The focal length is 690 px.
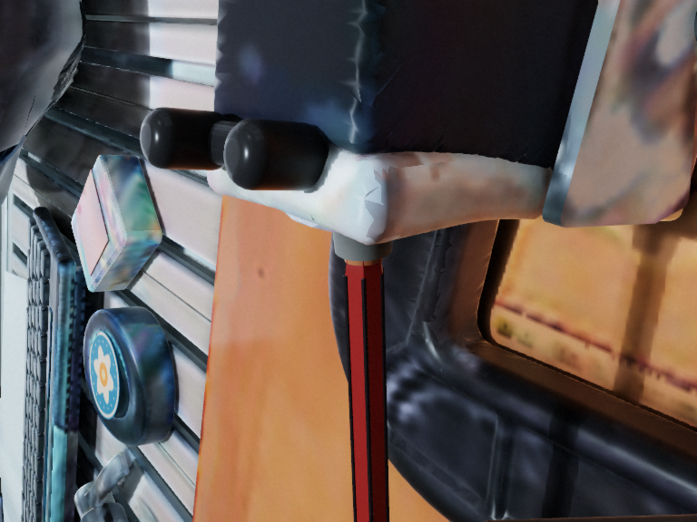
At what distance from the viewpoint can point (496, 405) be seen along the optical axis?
16.3 centimetres

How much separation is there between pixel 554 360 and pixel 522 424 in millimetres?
22

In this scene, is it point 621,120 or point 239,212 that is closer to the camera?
point 621,120

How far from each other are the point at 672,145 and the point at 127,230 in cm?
28.3

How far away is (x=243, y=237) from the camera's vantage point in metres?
0.290

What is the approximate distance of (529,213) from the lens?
0.384 ft

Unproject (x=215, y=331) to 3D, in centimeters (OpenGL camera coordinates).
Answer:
(-6.0, -3.2, -31.5)

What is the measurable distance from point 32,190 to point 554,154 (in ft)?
1.777

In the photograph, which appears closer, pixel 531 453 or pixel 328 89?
pixel 328 89

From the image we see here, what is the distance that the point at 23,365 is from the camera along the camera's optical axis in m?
0.624

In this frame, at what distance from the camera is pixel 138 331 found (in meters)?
0.360

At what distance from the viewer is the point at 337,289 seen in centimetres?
20.8

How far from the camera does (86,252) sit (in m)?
0.392

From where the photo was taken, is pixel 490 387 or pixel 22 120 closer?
pixel 490 387

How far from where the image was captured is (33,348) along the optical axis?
1.655 ft

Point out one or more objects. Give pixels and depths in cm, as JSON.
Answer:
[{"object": "silver metal fitting", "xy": [102, 500], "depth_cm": 41.2}, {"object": "small box", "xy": [126, 206], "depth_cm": 35.8}, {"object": "round black disc", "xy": [111, 346], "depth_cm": 36.6}, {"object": "black keyboard", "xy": [48, 497], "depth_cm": 47.2}, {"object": "red pencil", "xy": [365, 280], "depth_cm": 11.0}]

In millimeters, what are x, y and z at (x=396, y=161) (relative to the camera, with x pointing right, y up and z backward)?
(6, 13, -93)
